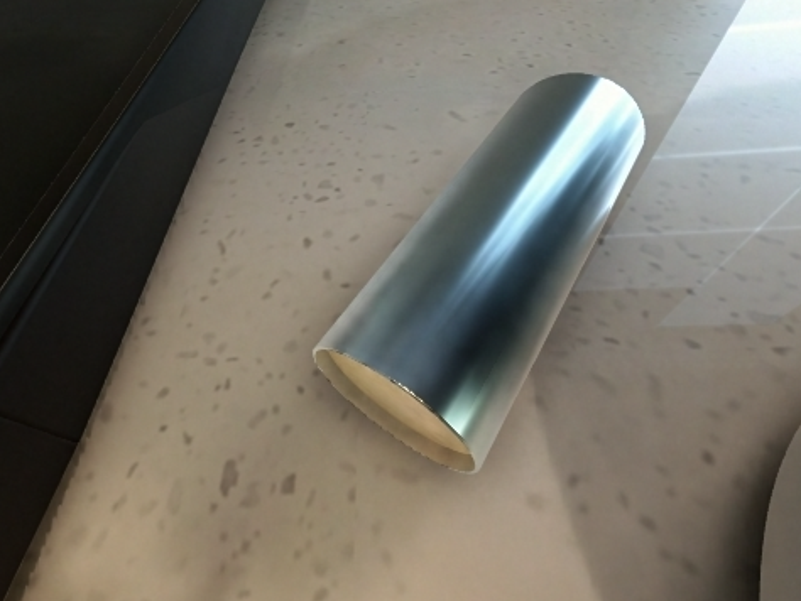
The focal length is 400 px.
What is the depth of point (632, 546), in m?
0.063
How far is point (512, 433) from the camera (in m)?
0.075
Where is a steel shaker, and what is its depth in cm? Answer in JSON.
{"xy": [397, 346], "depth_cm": 5.4}
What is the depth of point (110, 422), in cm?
8.5
